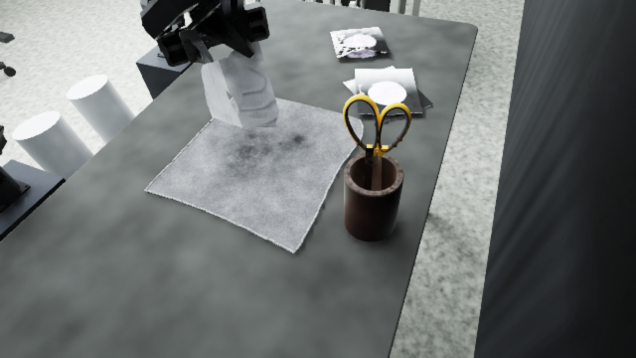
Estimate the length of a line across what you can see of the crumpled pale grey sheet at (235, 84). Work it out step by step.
Physical size ≈ 10.4 cm
Edges: (228, 56), (248, 127)
Apparent size = √((248 − 228)² + (127 − 56)²) = 74 px
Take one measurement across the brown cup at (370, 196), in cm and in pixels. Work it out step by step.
Physical size ≈ 7.7 cm
Edges: (343, 196), (400, 196)
Apparent size = 400 − 343 = 57 px
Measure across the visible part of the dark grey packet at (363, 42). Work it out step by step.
Physical size ≈ 12.8 cm
Edges: (334, 45), (385, 40)
Apparent size = √((385 − 334)² + (45 − 40)²) = 51 px
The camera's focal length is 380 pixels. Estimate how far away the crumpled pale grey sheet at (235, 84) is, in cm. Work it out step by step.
Distance from the camera = focal length × physical size ÷ apparent size = 380 × 10.4 ÷ 74 = 53.4 cm
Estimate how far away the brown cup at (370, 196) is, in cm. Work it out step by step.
Distance from the camera = focal length × physical size ÷ apparent size = 380 × 7.7 ÷ 57 = 51.3 cm
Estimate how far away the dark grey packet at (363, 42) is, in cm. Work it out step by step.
Distance from the camera = focal length × physical size ÷ apparent size = 380 × 12.8 ÷ 51 = 95.4 cm
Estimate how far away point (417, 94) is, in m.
0.784
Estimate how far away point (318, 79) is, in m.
0.857
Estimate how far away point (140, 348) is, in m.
0.485
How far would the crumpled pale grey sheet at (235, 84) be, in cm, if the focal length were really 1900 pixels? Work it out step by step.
Distance from the camera = focal length × physical size ÷ apparent size = 1900 × 10.4 ÷ 74 = 267.0 cm
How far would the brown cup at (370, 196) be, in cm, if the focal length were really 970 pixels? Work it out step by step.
Distance from the camera = focal length × physical size ÷ apparent size = 970 × 7.7 ÷ 57 = 131.0 cm
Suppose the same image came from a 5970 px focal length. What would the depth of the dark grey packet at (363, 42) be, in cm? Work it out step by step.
Distance from the camera = focal length × physical size ÷ apparent size = 5970 × 12.8 ÷ 51 = 1498.4 cm
